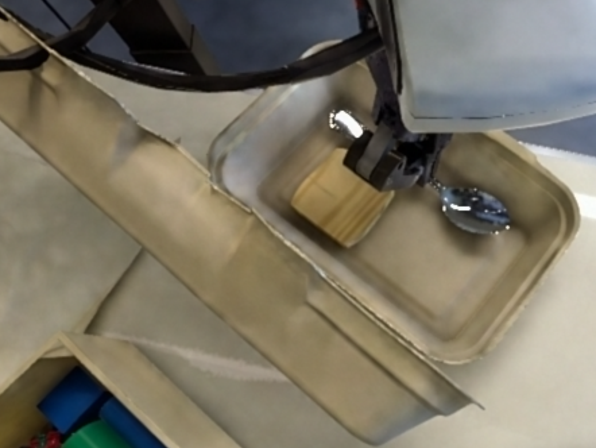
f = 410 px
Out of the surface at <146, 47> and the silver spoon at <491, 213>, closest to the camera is the silver spoon at <491, 213>.
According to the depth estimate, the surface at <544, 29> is 9.6 cm from the camera.
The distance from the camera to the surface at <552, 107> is 10.0 cm.
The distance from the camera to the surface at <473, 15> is 10.0 cm.
